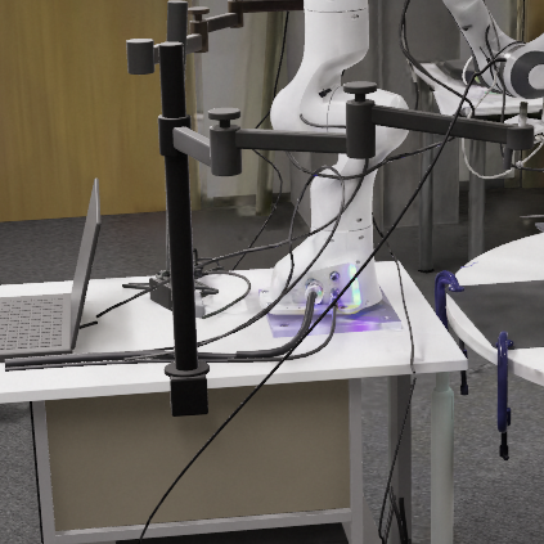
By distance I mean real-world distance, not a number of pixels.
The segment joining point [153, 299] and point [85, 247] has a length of 0.7 ft.
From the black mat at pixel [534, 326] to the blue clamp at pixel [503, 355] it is 0.6 ft.
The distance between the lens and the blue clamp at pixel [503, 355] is 8.9 ft.
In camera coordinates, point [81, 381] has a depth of 8.6 ft.
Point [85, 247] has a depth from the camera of 9.3 ft.
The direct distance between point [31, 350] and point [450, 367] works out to 2.3 ft.
